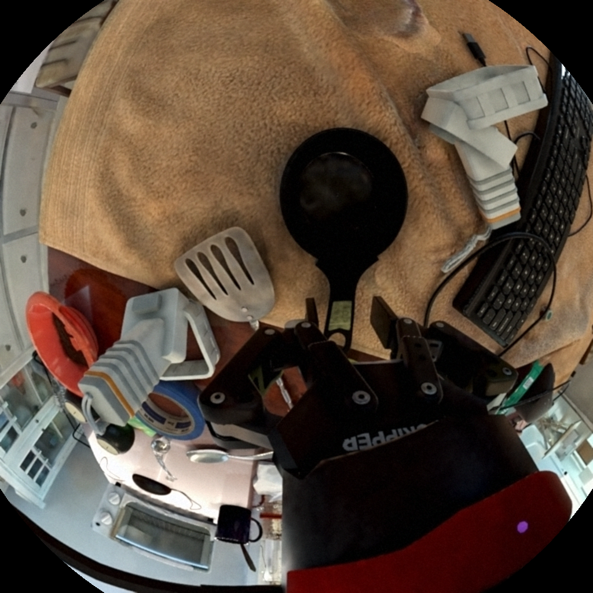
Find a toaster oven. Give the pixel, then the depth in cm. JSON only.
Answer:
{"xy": [156, 524], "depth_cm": 38.9}

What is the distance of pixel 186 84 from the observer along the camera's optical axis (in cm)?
13.1

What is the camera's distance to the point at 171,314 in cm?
17.6

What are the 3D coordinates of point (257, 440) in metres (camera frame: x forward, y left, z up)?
(0.074, 0.013, -0.050)

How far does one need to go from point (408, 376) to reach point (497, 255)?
7.20 inches

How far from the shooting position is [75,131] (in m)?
0.132

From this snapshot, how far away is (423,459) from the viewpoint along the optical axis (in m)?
0.034

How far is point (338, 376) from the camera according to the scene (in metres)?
0.082

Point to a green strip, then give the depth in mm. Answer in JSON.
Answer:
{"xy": [509, 402], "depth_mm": 263}

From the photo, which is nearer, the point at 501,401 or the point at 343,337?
the point at 501,401

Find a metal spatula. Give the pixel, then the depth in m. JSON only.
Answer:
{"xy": [251, 306], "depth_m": 0.202}

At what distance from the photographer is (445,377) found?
4.40 inches

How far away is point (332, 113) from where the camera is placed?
0.480 feet

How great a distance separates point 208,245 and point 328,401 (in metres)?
0.127

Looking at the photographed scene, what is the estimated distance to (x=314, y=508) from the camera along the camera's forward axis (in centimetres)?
3.6

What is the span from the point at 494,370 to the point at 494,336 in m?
0.192

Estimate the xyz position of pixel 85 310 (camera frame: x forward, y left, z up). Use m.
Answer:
(0.217, 0.255, -0.017)

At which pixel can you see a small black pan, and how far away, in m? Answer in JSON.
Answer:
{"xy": [355, 214], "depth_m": 0.174}

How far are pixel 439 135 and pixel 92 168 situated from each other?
11.32 inches

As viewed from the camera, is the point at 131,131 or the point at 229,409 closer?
the point at 229,409

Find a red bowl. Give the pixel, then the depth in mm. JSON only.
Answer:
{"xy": [52, 325], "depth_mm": 209}

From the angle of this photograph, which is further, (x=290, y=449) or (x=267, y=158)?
(x=267, y=158)
